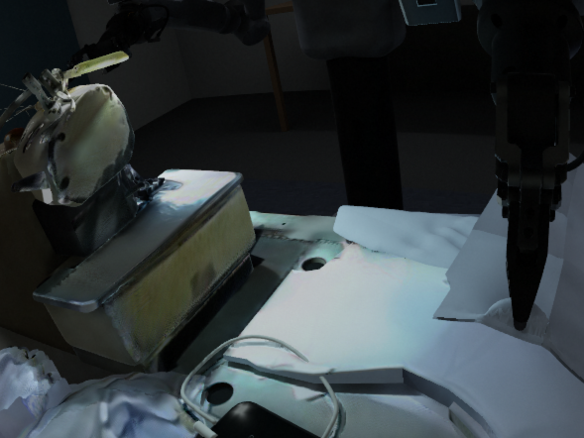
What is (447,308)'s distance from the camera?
0.244 meters

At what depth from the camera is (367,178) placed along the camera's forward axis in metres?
1.084

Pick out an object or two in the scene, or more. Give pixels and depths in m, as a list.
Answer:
- sewing machine [47,194]: 0.384 m

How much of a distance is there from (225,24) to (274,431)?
1055 mm

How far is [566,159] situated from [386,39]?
29.86 inches

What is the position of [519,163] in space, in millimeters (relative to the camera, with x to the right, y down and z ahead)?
(108, -29, 224)

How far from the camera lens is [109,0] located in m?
0.896

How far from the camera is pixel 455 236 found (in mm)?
470

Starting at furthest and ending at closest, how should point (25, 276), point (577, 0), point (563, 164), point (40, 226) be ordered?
1. point (25, 276)
2. point (40, 226)
3. point (577, 0)
4. point (563, 164)

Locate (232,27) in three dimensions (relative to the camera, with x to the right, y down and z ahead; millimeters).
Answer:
(-151, -478, 1193)

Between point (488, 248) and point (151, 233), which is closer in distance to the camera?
point (488, 248)

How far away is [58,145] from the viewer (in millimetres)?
368

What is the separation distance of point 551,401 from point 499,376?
0.041 metres

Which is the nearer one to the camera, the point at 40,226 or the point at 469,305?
the point at 469,305

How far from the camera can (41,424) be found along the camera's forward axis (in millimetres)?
329

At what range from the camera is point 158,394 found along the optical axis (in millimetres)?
361

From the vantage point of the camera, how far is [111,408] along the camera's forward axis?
0.321m

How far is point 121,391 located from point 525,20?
36.5cm
